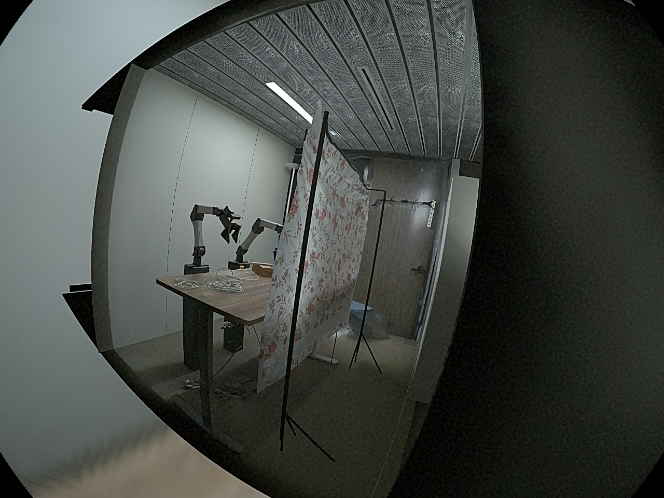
Question: Of the point at column 315, row 320 and the point at column 415, row 277, which sits deeper in the scene?
Answer: the point at column 415, row 277

Question: Quick sanity check: the point at column 231, row 400 more than 4 metres out from the camera? Yes or no?
Answer: no

Question: How far does the camera sit from the point at column 179, row 198? (in metres)
Answer: 2.23 metres

Question: Say how far the point at column 315, row 320 is from the point at column 415, row 277. (in metres)
Answer: 2.06 metres

Question: From this vantage point, how far off is the point at column 467, row 223? (in metres)
Answer: 1.78 metres

Question: How far is the point at column 110, row 329 from me, looking through this camera? (in metres)
Answer: 1.66 metres

Question: What depth does the camera see the point at column 196, row 275 at? (in metres)
Answer: 1.55 metres

